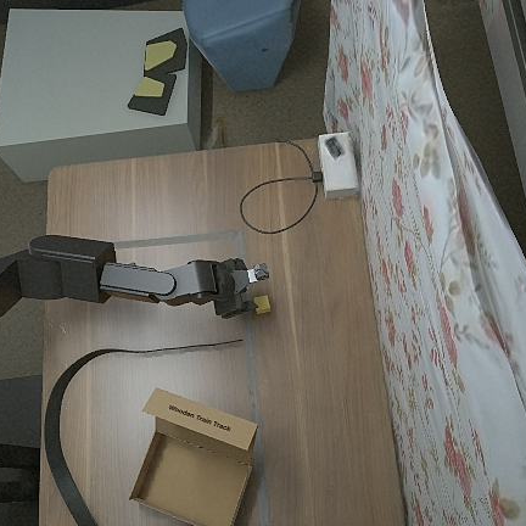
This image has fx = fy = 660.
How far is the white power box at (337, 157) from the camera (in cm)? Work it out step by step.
True size ≈ 14.5 cm
Endpoints: (334, 133), (342, 197)
Apparent size = sqrt((342 - 334)^2 + (197 - 133)^2) = 64 px
Depth = focal length * true size / apparent size = 660 * 14.5 / 64 = 149.5 cm
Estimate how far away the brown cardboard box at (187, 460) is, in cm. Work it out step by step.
True size ≈ 21.1 cm
Endpoints: (148, 447), (248, 480)
Apparent size = sqrt((248 - 148)^2 + (480 - 447)^2) = 105 px
Depth = focal length * true size / apparent size = 660 * 21.1 / 105 = 132.6 cm
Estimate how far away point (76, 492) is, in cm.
135.2
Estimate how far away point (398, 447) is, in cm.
130.3
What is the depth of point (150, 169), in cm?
156.6
